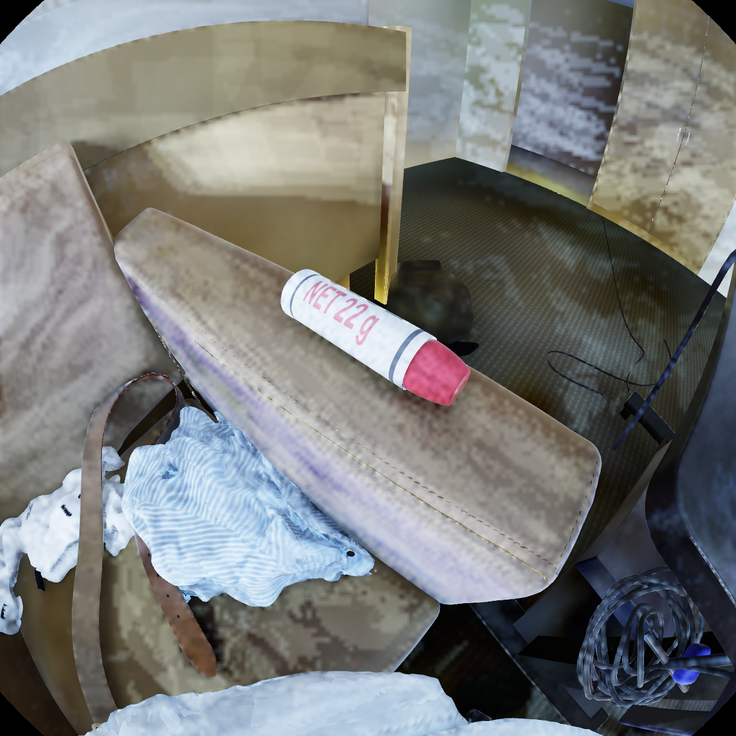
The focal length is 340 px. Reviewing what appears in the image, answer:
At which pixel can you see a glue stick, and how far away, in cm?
[328,306], 19.9 cm

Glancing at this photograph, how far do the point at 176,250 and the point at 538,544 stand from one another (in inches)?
15.82

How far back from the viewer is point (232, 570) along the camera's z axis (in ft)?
0.877

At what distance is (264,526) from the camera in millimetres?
305

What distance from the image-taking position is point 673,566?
91mm

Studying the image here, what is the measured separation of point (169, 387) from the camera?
1.588ft

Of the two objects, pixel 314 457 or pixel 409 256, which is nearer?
pixel 314 457

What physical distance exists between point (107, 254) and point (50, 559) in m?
0.424

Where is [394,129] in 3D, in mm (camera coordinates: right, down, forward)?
(76, -682, 796)

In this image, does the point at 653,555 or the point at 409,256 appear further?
the point at 409,256

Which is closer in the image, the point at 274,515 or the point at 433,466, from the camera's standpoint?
the point at 433,466

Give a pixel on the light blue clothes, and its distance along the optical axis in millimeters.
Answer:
[229, 509], 303 millimeters

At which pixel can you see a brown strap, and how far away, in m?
(94, 528), 0.291 m

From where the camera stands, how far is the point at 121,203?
1.498ft

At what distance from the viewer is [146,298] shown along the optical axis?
309 millimetres

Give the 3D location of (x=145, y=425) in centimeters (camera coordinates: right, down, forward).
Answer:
(-40.7, 10.6, 52.0)

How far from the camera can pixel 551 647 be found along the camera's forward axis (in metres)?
0.406

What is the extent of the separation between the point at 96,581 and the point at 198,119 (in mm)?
717

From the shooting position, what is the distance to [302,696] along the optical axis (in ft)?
0.202

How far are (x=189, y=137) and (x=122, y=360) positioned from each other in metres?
0.439
